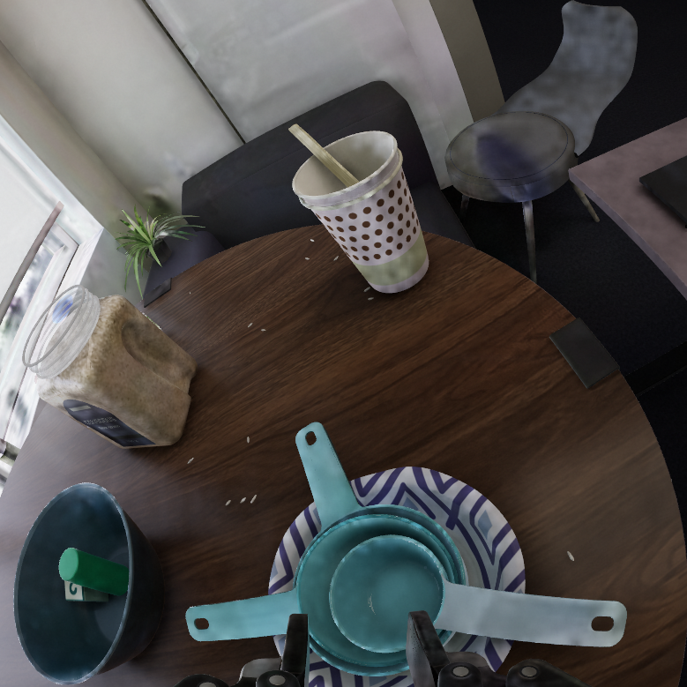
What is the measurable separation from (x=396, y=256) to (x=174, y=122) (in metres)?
1.654

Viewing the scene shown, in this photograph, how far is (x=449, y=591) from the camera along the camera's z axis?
180 mm

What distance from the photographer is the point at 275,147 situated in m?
1.499

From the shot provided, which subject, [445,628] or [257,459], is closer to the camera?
[445,628]

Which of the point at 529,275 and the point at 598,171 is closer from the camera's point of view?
the point at 598,171

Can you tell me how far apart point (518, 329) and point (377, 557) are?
7.52 inches

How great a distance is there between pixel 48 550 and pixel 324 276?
38.9 centimetres

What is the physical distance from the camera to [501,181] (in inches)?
53.35

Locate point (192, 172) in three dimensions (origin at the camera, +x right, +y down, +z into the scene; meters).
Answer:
(-0.655, -0.744, 1.769)

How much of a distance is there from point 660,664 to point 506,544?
12.2 cm

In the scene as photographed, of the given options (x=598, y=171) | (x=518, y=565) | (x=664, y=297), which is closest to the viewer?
(x=518, y=565)

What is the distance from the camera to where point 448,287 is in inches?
14.45

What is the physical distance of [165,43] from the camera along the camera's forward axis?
1.321m

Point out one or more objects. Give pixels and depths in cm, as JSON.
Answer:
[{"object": "patterned cup", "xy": [388, 261], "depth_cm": 35.2}, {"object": "teal utensil", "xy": [381, 599], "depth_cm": 21.8}, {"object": "paper cup", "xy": [376, 154], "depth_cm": 34.7}, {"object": "chair", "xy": [539, 133], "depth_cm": 140.1}, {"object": "dark blue bowl", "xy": [49, 639], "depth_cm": 26.8}, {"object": "big jar", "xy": [93, 381], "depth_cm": 31.8}]

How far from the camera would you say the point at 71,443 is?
481 millimetres

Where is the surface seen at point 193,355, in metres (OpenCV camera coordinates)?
(-0.163, 0.014, 0.466)

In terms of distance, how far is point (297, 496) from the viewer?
1.035 ft

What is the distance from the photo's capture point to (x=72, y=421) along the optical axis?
0.508 metres
